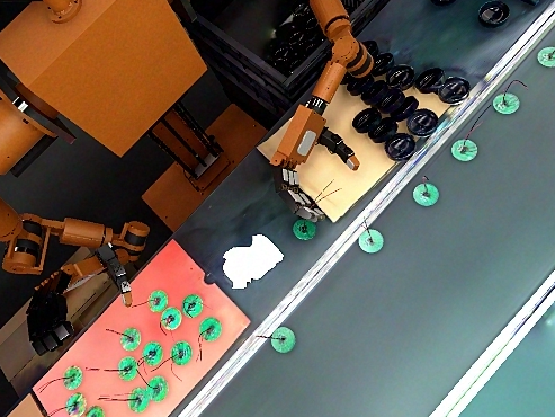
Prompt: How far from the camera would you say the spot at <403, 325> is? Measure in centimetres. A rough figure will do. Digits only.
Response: 101

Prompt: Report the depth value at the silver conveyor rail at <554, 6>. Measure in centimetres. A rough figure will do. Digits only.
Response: 116

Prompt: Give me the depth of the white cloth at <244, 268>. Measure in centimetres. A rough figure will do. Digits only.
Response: 111

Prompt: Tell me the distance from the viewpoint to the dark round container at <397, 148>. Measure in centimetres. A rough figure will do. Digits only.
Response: 113

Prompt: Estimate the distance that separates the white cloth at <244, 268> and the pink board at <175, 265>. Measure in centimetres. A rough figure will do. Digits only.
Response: 21

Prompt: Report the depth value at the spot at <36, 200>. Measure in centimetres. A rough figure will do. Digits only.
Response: 231

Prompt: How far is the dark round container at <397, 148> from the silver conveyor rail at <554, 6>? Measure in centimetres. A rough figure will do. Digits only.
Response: 57

